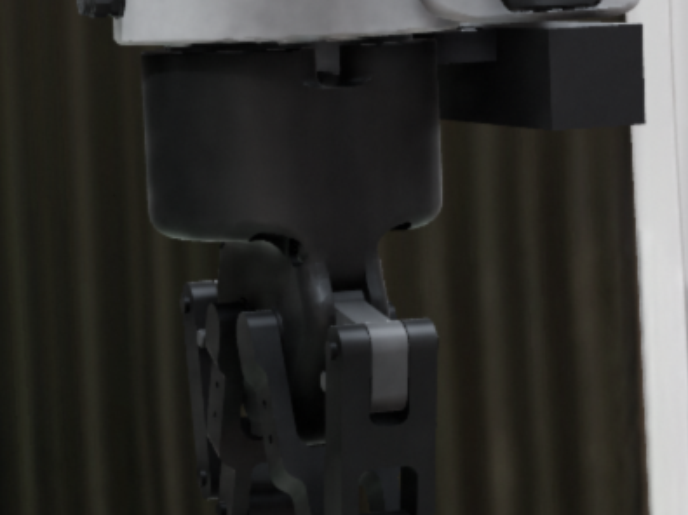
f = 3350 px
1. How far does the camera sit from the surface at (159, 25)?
Roughly 32.3 in from the viewpoint.
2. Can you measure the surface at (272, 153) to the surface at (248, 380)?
Estimated: 2.4 in.
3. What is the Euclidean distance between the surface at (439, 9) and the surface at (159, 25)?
approx 2.7 in
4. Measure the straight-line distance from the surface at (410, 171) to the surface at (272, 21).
Somewhere around 2.1 in.
